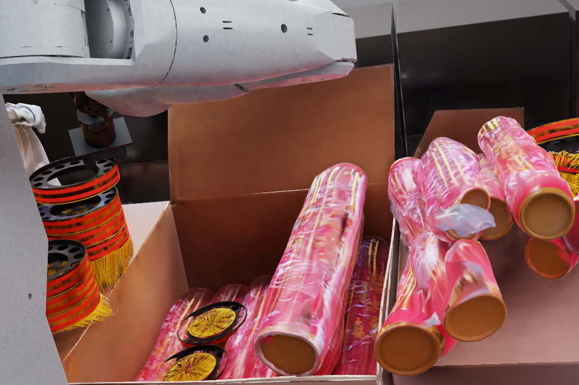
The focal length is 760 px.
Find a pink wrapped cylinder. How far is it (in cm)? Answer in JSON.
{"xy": [307, 254], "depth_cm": 131.9}
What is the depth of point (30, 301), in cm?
94.9
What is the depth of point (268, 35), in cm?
86.4
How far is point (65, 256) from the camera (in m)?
1.388
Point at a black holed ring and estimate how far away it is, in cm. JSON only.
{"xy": [49, 193], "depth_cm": 135.7}
